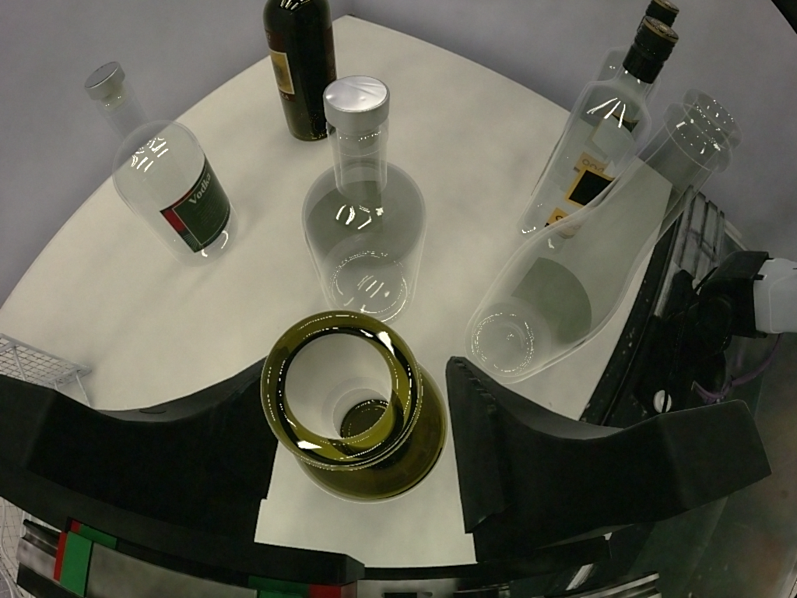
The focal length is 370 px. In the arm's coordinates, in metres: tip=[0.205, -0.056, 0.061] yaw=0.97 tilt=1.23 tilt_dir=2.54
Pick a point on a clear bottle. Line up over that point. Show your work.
Clear bottle: at (189, 222)
Going straight down, the gripper lands at: (370, 355)
Gap right in the picture ≈ -0.187 m
Gap up in the picture ≈ 0.151 m
Picture right, in the arm's axes = (cos(yaw), sin(yaw)) = (cos(0.97), sin(0.97)) = (0.565, 0.825)
Picture up, in the arm's axes = (-sin(yaw), cos(yaw)) = (-0.825, 0.565)
Move = gap right * picture right + gap up * picture up = -0.187 * (0.565, 0.825) + 0.151 * (-0.825, 0.565) = (-0.230, -0.069) m
New position = tip + move = (0.205, -0.056) + (-0.230, -0.069) = (-0.025, -0.125) m
Length of the move = sqrt((-0.230)^2 + (-0.069)^2) = 0.240 m
Lined up to begin with (within 0.02 m)? 0.240 >= 0.02, so no
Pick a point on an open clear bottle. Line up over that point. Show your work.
Open clear bottle: at (519, 323)
Going straight down, the gripper lands at: (370, 355)
Gap right in the picture ≈ 0.090 m
Gap up in the picture ≈ 0.038 m
Picture right, in the arm's axes = (cos(yaw), sin(yaw)) = (cos(0.97), sin(0.97)) = (0.565, 0.825)
Picture up, in the arm's axes = (-sin(yaw), cos(yaw)) = (-0.825, 0.565)
Move = gap right * picture right + gap up * picture up = 0.090 * (0.565, 0.825) + 0.038 * (-0.825, 0.565) = (0.019, 0.096) m
New position = tip + move = (0.205, -0.056) + (0.019, 0.096) = (0.224, 0.040) m
Length of the move = sqrt(0.019^2 + 0.096^2) = 0.098 m
Lined up to begin with (within 0.02 m)? 0.098 >= 0.02, so no
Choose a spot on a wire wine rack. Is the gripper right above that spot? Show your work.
Wire wine rack: at (88, 369)
Going straight down, the gripper lands at: (370, 355)
Gap right in the picture ≈ -0.340 m
Gap up in the picture ≈ 0.008 m (as if seen from straight overhead; perspective puts the point's pixel below the landing spot)
Picture right, in the arm's axes = (cos(yaw), sin(yaw)) = (cos(0.97), sin(0.97)) = (0.565, 0.825)
Picture up, in the arm's axes = (-sin(yaw), cos(yaw)) = (-0.825, 0.565)
Move = gap right * picture right + gap up * picture up = -0.340 * (0.565, 0.825) + 0.008 * (-0.825, 0.565) = (-0.199, -0.276) m
New position = tip + move = (0.205, -0.056) + (-0.199, -0.276) = (0.006, -0.332) m
Length of the move = sqrt((-0.199)^2 + (-0.276)^2) = 0.340 m
Lined up (within 0.02 m)? 0.340 >= 0.02, so no
